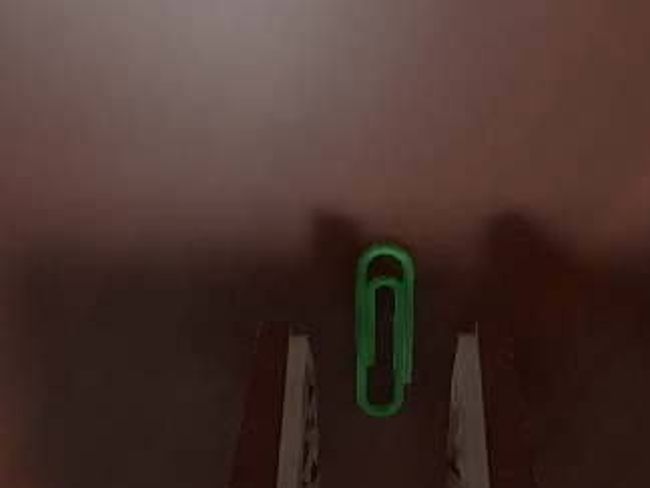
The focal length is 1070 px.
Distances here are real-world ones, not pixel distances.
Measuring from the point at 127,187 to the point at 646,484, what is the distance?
0.294 feet

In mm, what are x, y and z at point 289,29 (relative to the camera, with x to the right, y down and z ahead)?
(-4, -26, 131)

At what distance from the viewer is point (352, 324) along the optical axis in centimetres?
15.0

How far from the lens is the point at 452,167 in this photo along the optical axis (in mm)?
138

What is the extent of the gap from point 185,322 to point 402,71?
0.048 metres

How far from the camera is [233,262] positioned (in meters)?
0.147

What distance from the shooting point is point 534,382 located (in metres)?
0.153

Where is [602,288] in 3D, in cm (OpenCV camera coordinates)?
(3.8, 0.6, 14.6)

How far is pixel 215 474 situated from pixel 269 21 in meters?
0.072

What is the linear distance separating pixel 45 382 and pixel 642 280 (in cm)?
8.7

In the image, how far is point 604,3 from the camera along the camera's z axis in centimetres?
12.7

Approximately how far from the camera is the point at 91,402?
0.521 ft

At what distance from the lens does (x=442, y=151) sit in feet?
0.450

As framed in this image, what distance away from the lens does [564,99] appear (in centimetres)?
13.3

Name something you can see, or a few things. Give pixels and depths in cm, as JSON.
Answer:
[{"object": "green paper clip", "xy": [364, 304], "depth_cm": 14.6}]
